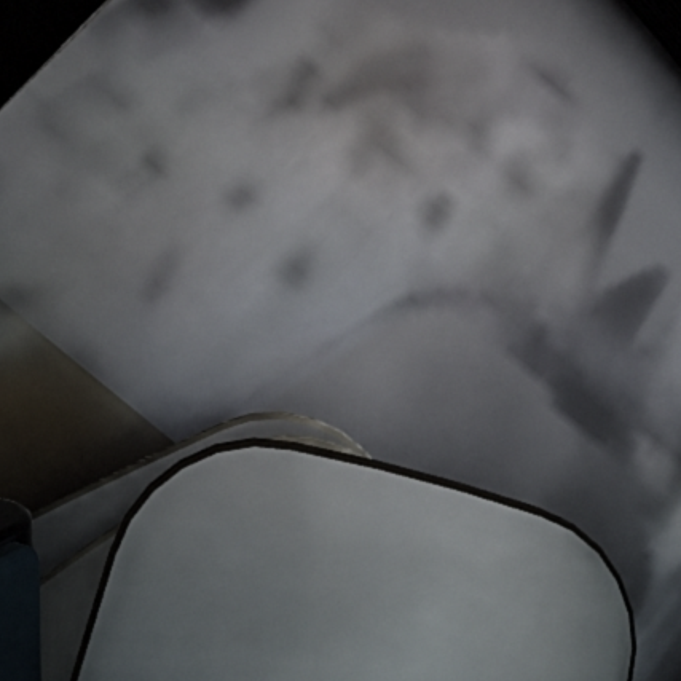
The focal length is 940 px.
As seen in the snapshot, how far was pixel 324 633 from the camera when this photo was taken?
12.3 cm

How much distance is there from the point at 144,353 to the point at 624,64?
110 millimetres

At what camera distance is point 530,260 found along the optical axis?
0.181 metres

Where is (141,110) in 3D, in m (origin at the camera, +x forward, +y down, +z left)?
(0.162, -0.040, 0.035)

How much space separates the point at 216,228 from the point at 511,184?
0.188 feet

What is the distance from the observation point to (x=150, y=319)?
0.161m

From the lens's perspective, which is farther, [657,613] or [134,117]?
[657,613]

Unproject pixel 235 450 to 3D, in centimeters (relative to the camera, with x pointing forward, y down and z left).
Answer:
(11.9, 1.4, 1.3)

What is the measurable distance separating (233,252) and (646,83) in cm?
9.0

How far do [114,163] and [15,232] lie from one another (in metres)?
0.021

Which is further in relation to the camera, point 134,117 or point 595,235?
point 595,235

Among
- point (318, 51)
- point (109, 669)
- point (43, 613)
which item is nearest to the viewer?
point (109, 669)

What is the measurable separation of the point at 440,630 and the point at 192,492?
3.7 centimetres

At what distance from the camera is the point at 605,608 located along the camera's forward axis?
0.424 ft

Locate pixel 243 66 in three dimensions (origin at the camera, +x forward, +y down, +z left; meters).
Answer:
(0.167, -0.050, 0.018)

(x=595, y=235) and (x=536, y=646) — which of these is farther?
(x=595, y=235)

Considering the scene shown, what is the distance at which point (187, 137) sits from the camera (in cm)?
16.4

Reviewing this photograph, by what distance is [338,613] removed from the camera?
4.85 inches

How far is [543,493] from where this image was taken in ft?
0.590

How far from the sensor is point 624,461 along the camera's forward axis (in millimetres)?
184

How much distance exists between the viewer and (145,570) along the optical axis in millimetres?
119

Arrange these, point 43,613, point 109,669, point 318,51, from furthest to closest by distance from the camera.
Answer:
point 318,51, point 43,613, point 109,669
